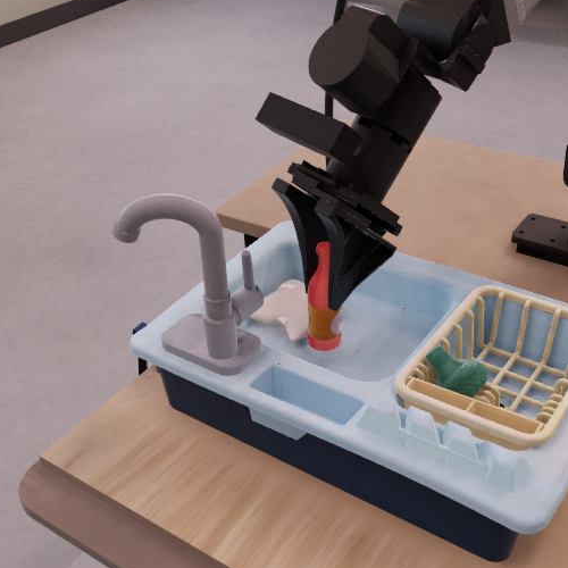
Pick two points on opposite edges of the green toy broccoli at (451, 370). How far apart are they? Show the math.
Actual size ≈ 5.0 cm
Endpoints: (428, 361), (484, 384)
Size in pixels = √((484 − 428)² + (384 − 361)²) = 61 px
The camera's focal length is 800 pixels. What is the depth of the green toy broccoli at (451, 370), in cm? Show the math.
Depth = focal length × actual size / size in pixels = 800 × 5.0 / 61 = 65.6 cm
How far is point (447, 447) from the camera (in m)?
0.600
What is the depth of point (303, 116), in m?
0.624
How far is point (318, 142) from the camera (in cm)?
60.8
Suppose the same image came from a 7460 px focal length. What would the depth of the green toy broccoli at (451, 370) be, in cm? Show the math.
Depth = focal length × actual size / size in pixels = 7460 × 5.0 / 61 = 611.5 cm
